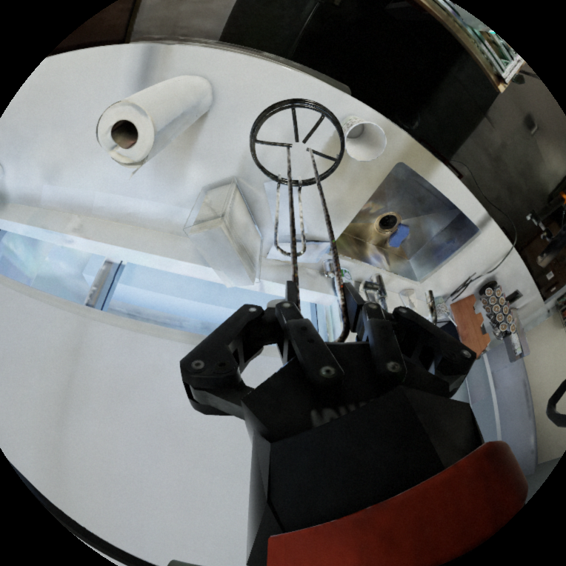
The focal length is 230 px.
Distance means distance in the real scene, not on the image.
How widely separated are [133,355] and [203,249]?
0.362m

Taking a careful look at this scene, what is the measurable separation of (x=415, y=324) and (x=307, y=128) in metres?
0.505

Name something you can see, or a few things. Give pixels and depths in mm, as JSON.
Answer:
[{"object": "paper towel roll", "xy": [122, 134], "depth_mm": 211}, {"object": "chrome tap", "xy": [380, 293], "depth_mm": 842}, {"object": "black wire paper towel holder", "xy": [266, 116], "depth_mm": 277}, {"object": "clear napkin holder", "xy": [215, 198], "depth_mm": 499}, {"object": "patterned paper cup", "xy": [355, 130], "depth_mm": 427}, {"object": "wooden organizer", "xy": [472, 333], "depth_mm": 978}]

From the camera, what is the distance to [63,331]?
0.436 meters

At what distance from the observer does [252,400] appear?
6.9 centimetres

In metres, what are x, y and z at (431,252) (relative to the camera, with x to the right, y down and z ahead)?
(0.724, -0.150, 0.931)

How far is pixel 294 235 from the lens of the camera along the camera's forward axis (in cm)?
19.1

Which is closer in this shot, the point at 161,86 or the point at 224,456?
the point at 161,86

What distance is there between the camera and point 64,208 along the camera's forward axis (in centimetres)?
54.1

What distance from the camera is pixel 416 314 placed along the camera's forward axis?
11.6 cm

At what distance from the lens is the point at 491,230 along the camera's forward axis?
0.640m

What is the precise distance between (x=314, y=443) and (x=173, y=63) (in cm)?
60.7

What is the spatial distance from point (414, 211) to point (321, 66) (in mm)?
926

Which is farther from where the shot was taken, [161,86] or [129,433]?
[129,433]

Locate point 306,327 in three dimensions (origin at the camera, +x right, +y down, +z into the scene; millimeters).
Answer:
(10, 20, 97)

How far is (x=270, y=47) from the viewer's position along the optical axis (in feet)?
2.341

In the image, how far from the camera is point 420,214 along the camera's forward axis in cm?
82.5

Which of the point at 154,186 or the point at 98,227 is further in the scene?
the point at 98,227
